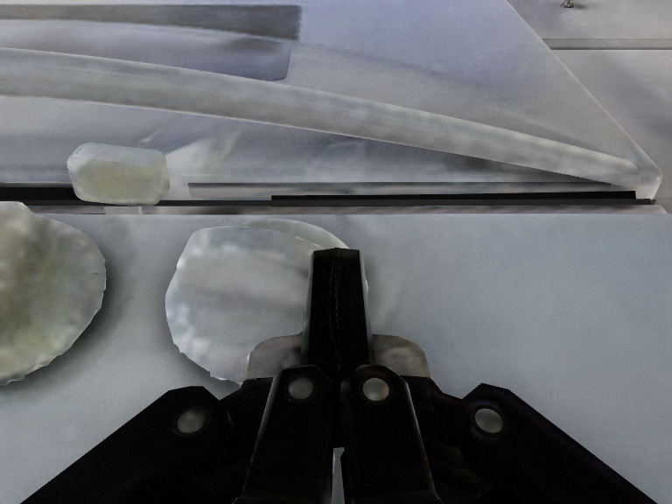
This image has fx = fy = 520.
the point at (546,165) ahead of fingertips along the tool axis: 0.090 meters
the point at (472,144) lateral position vs fingertips: Right by 0.054 meters
the point at (546,165) lateral offset from the fingertips: Right by 0.086 meters
forward gap from the fingertips along the approach axis to the point at (219,17): 0.311 meters
